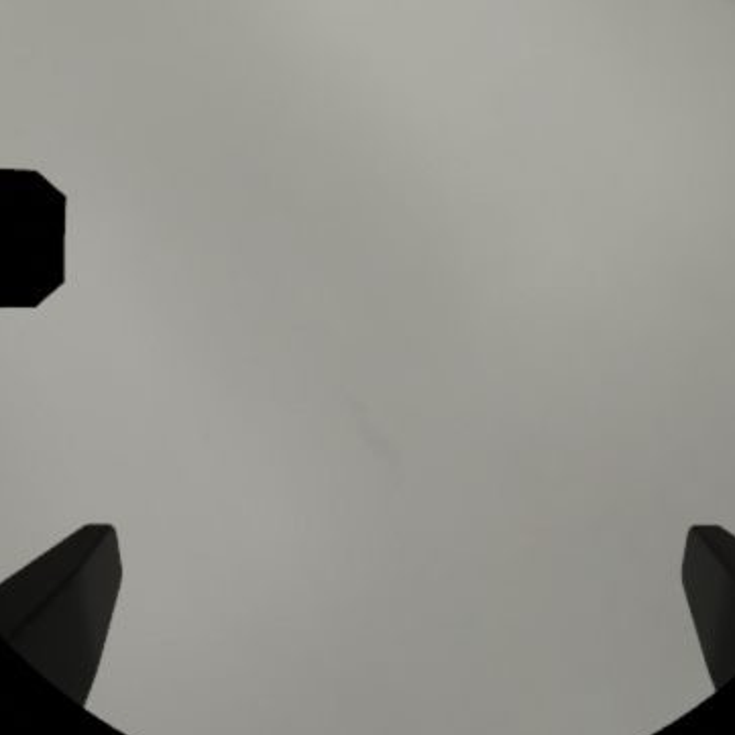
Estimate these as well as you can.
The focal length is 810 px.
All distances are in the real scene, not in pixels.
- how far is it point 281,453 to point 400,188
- About 14.2 cm.
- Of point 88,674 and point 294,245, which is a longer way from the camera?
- Point 294,245, it's more distant.
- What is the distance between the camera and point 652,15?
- Roughly 35.5 cm.
